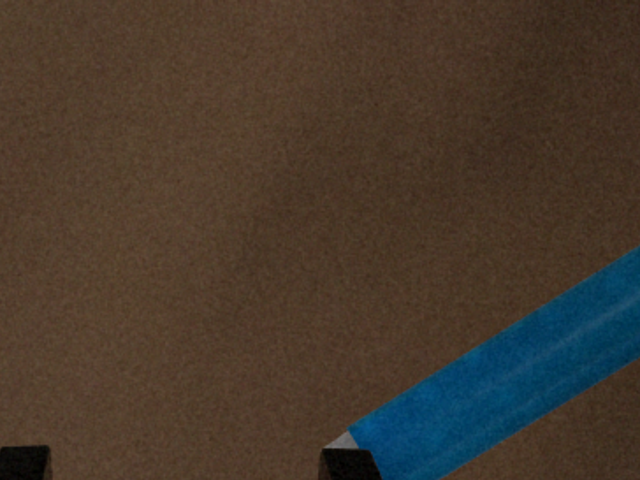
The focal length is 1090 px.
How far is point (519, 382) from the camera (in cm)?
17.0
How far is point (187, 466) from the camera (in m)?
0.350
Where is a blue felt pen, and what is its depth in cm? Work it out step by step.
Location: (533, 375)
Edge pixels: (522, 318), (572, 398)
Apparent size = √((572 − 522)² + (398 − 318)²) = 94 px
Real size ≈ 1.5 cm
Distance = focal length × real size ÷ apparent size = 1090 × 1.5 ÷ 94 = 17.4 cm
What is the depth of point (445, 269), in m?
0.348
